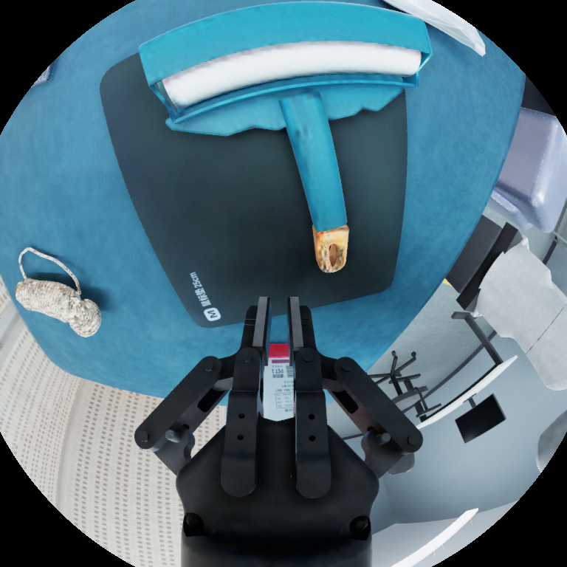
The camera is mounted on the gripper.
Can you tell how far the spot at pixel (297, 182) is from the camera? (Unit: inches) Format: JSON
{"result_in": 6.5}
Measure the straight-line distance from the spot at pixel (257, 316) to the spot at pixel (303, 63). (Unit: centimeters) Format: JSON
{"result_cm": 14.8}
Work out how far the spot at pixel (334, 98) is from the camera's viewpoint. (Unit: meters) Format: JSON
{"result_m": 0.105}
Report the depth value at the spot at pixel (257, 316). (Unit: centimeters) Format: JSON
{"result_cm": 12.1}
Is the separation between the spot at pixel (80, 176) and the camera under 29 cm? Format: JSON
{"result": true}
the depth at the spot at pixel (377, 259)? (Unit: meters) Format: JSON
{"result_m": 0.224}
